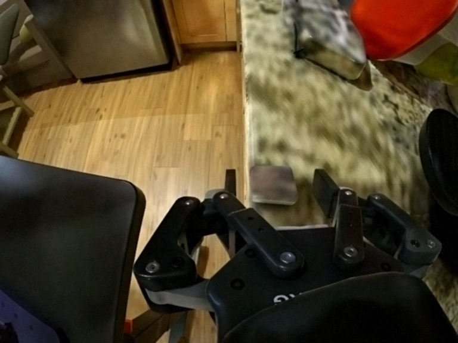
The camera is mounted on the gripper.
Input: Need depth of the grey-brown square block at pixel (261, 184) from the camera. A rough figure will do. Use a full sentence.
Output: The camera is separated from the grey-brown square block at pixel (261, 184) by 17 cm.
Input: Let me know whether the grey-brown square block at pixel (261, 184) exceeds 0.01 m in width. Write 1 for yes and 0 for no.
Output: 1
